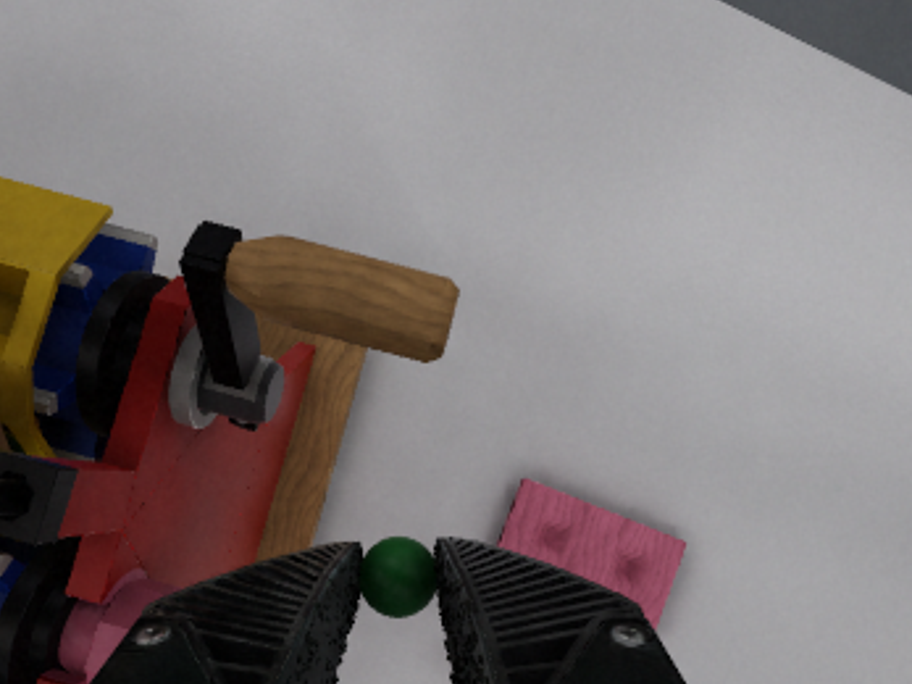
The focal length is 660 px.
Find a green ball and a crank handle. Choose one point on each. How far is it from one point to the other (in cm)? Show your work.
Green ball: at (387, 566), depth ~ 14.0 cm
Crank handle: at (335, 311), depth ~ 14.2 cm
Gap across the image ~ 5.5 cm
Depth gap = 14.2 - 14.0 = 0.2 cm
Total distance = sqrt(gap across the image**2 + depth gap**2) = sqrt(5.5**2 + 0.2**2) = 5.5 cm
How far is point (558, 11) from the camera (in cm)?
37.4
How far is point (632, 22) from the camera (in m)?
0.37
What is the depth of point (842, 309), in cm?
35.7
